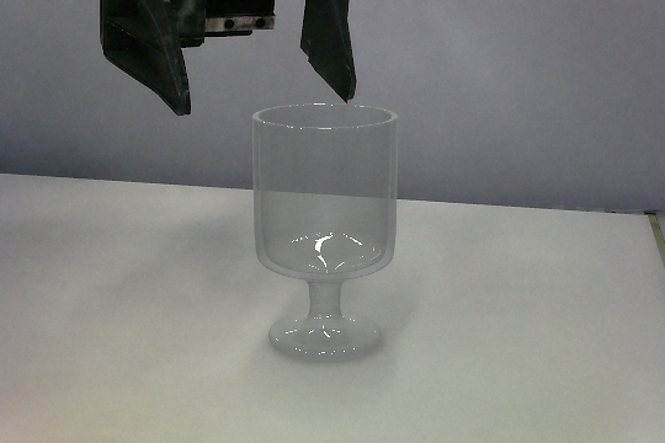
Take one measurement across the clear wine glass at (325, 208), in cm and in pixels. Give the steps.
Physical size ≈ 12.8 cm
Opposite edges: (325, 103), (325, 360)
Size in the image = 360 - 103 = 257 px
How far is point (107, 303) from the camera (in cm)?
50.6
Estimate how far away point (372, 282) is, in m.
0.539
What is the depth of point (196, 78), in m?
0.806
